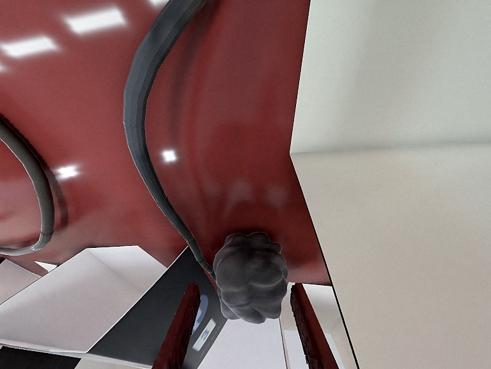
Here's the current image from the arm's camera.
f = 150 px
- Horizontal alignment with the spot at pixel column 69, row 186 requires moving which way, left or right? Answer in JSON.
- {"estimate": "left"}
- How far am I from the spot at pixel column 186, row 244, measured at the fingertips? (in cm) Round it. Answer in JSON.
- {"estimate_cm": 6}
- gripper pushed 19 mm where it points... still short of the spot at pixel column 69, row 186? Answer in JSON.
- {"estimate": false}
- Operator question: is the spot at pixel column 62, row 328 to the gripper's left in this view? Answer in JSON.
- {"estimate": true}
